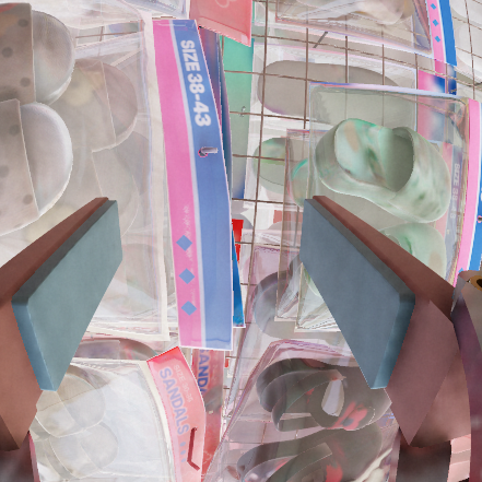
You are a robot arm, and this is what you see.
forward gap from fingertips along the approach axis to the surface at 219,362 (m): 0.16
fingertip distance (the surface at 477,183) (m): 0.31
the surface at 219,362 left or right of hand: right
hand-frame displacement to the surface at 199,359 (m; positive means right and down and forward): -0.01, 0.18, 0.15
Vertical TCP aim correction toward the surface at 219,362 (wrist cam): down
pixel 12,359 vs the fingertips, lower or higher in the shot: lower
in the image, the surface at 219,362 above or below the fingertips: below
